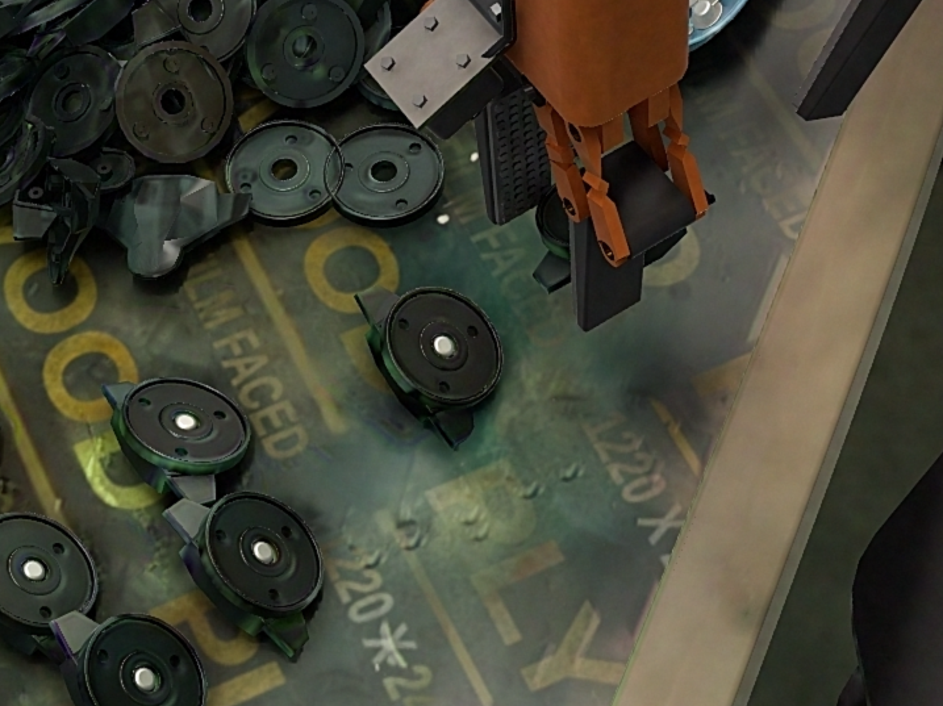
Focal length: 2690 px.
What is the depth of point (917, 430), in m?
1.71
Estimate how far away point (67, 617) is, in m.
0.84
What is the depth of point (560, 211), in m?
0.84
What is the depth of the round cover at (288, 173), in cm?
97.8
